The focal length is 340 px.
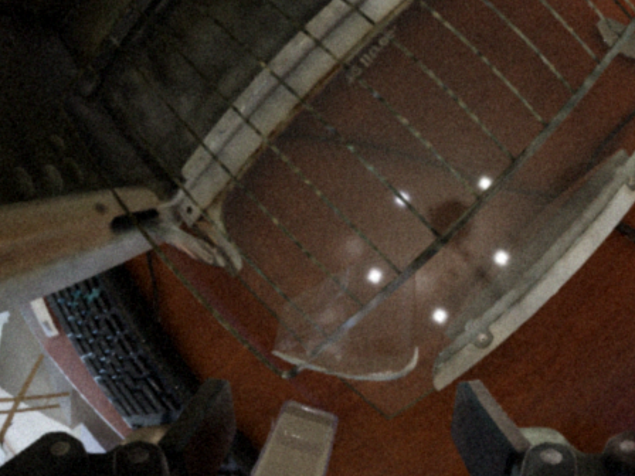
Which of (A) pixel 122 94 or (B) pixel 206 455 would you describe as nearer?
(B) pixel 206 455

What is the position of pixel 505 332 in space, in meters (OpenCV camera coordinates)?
(0.095, 0.051, 0.153)

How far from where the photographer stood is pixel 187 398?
0.23m

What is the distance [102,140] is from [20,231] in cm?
9.8

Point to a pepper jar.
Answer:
(289, 469)

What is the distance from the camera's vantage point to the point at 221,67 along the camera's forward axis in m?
0.17

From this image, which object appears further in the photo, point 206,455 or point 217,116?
point 217,116

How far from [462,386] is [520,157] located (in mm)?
82

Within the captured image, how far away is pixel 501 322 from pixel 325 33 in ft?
0.57

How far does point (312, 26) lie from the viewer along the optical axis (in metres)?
0.14

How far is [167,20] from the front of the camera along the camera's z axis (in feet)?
0.55

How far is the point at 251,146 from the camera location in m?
0.17

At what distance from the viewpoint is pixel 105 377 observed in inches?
10.31

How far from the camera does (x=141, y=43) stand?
0.571ft

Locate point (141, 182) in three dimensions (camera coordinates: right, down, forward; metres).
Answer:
(-0.100, -0.029, 0.172)

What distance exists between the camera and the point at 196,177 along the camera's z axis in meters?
0.18

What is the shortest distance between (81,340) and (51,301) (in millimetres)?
51

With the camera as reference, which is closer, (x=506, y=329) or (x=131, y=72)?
(x=506, y=329)
